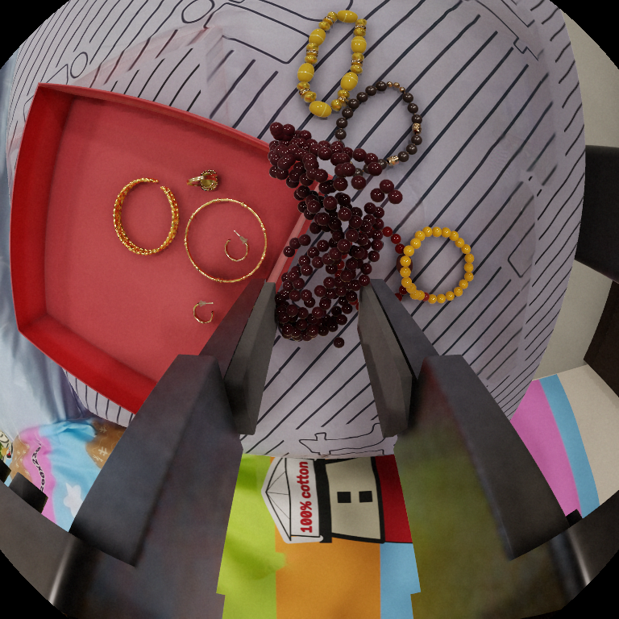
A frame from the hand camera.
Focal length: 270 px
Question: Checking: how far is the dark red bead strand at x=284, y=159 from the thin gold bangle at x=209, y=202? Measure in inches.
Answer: 5.2 in

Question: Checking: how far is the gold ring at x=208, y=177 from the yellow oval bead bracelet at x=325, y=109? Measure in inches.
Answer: 3.3 in

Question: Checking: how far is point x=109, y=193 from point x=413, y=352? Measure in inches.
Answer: 9.2 in

